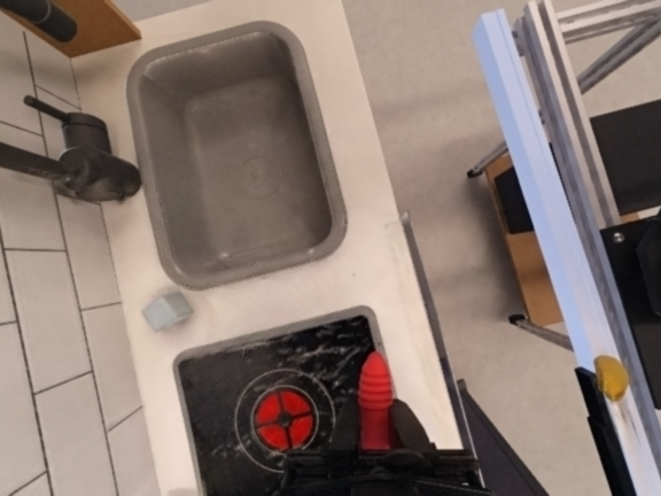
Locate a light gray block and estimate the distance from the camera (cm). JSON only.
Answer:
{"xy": [166, 305], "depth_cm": 23.8}

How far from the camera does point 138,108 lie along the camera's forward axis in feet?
0.901

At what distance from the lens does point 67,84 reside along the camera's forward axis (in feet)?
0.924

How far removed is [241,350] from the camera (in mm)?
249

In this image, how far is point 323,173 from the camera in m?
0.245

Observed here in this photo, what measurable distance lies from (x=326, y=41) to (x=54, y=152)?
263 millimetres

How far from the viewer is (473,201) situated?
72.3cm

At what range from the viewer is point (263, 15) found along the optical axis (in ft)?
0.873

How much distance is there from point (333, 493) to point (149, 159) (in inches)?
11.97

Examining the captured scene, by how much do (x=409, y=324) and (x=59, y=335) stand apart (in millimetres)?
276

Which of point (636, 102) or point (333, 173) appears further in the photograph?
point (636, 102)

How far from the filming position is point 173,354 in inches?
10.32

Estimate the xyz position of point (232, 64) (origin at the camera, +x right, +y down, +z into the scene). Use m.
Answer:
(-0.102, -0.201, 0.295)

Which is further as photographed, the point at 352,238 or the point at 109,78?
the point at 109,78

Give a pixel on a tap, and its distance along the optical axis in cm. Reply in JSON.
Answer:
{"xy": [82, 117], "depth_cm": 24.4}

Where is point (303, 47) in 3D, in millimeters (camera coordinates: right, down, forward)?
(-22, -199, 258)

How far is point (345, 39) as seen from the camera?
0.253 metres

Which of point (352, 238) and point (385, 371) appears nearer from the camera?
point (385, 371)

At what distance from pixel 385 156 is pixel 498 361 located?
2.275 ft
